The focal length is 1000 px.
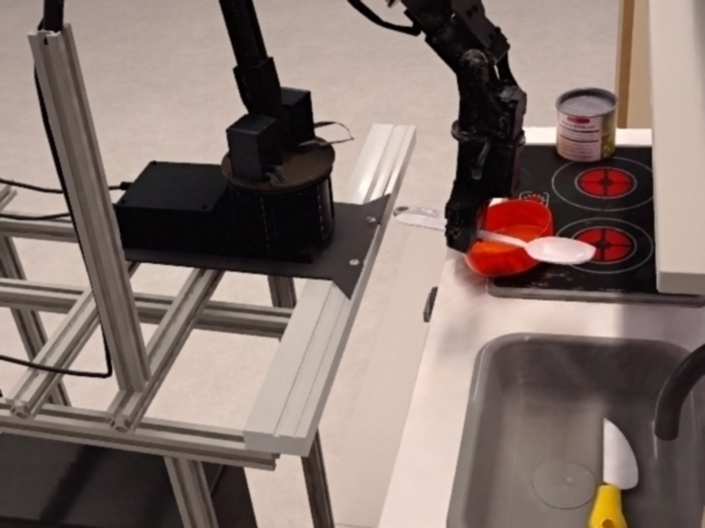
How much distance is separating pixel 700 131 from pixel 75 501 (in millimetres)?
666

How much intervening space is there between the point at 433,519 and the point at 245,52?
1.349 feet

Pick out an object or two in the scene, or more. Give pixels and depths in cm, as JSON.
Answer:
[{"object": "knife", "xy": [605, 509], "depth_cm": 72.0}, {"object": "white spoon", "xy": [541, 251], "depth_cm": 81.9}, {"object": "tap spout", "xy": [679, 380], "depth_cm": 59.4}, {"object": "can", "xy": [590, 133], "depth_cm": 103.8}]

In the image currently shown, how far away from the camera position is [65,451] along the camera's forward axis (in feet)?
3.234

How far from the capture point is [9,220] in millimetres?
1026

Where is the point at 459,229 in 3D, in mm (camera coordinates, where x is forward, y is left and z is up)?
(788, -85, 27)

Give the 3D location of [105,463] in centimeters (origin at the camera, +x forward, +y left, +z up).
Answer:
(96.6, 23.9, -19.3)

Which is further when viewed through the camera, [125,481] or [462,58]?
[125,481]

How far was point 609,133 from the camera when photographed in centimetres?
104.7

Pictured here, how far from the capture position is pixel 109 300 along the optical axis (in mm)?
732

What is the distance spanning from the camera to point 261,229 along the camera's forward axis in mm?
889

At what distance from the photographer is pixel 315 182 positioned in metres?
0.869

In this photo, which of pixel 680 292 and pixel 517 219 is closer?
pixel 680 292

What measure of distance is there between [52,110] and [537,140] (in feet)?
2.067

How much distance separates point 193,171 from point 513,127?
0.341m

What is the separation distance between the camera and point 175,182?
0.938 meters

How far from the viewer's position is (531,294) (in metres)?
0.883
